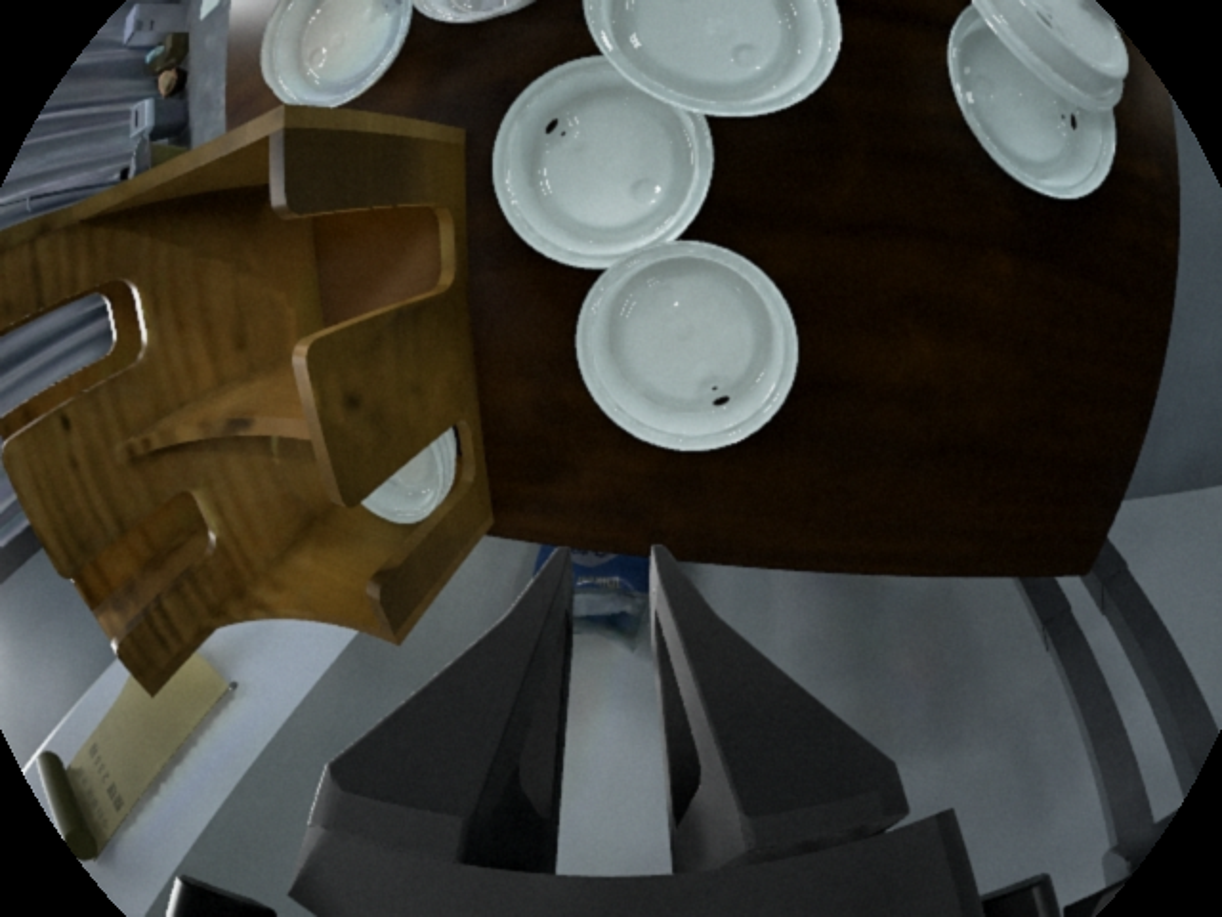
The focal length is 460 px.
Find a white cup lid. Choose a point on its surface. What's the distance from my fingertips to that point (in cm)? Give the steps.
Where the fingertips would meet: pixel (611, 564), depth ≈ 10.9 cm
White cup lid: pixel (650, 384), depth ≈ 20.7 cm
Forward = object depth - fingertip depth = 20.7 - 10.9 = 9.8 cm
Right of the fingertips ≈ 1.8 cm
Down from the fingertips ≈ -5.9 cm
Total distance = √(forward² + right² + down²) = √(9.8² + 1.8² + (-5.9)²) = 11.6 cm
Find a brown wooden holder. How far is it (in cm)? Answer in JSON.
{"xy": [172, 459], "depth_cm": 15.1}
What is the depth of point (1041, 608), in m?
0.365
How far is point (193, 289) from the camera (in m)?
0.146
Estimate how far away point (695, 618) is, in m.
0.072
